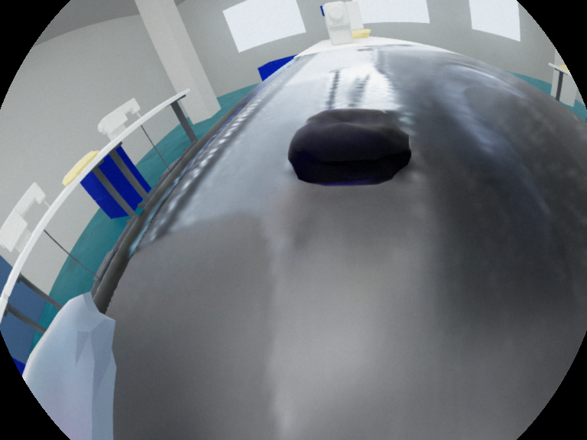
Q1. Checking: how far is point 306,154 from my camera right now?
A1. 76mm.

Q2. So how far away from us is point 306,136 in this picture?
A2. 83mm.

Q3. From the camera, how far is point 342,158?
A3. 70mm.

